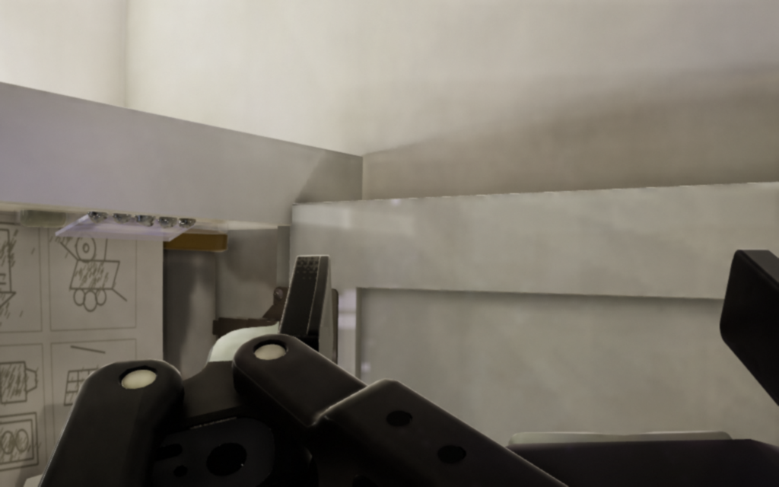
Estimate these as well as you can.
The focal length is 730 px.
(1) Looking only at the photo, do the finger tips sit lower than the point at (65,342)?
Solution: no
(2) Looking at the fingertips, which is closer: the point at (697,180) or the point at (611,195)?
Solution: the point at (611,195)
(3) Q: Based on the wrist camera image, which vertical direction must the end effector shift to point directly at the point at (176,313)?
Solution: down
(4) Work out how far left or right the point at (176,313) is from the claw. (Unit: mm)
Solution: left: 177 millimeters
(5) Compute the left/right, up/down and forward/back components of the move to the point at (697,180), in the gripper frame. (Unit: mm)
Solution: right: 152 millimeters, then down: 58 millimeters, then forward: 239 millimeters
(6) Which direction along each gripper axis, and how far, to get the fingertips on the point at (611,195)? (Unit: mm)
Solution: right: 92 millimeters, then down: 55 millimeters, then forward: 206 millimeters
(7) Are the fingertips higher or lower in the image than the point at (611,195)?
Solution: lower
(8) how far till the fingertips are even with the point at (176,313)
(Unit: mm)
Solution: 319 millimeters
